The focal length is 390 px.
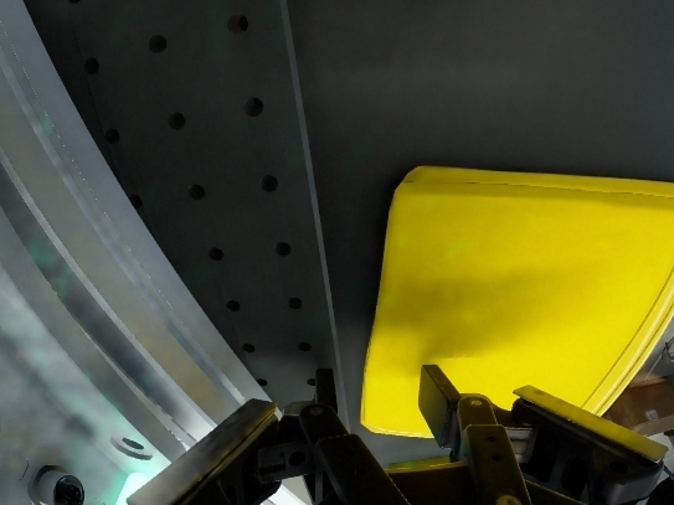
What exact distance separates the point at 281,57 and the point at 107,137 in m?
0.066

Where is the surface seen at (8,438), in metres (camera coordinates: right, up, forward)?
(-0.092, -0.052, 0.074)

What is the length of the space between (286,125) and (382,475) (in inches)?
3.83

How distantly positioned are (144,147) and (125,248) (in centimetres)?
3.5

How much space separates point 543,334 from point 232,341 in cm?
14.3

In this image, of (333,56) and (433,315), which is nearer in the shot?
(333,56)

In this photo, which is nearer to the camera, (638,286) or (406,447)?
(638,286)

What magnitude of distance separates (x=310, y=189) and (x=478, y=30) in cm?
7.5

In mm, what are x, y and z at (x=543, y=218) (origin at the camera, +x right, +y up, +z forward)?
(76, 13, 132)

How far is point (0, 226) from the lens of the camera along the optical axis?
6.8 centimetres

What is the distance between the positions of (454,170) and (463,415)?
0.264ft

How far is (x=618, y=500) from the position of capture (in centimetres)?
6.8

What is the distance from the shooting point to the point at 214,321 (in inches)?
6.27

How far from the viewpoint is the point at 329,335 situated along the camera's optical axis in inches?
6.33

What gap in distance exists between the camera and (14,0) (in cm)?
7.7

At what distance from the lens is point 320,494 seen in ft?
0.306

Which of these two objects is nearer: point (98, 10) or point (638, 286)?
point (98, 10)

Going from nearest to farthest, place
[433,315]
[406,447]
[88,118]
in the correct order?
[88,118]
[433,315]
[406,447]

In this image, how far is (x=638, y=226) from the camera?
0.427 feet

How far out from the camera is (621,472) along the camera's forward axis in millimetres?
74

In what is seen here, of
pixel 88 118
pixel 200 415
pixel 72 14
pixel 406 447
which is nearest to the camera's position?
pixel 72 14

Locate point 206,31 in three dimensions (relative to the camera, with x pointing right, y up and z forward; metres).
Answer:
(-0.036, 0.063, 0.095)

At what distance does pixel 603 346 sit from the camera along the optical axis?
16.9 cm
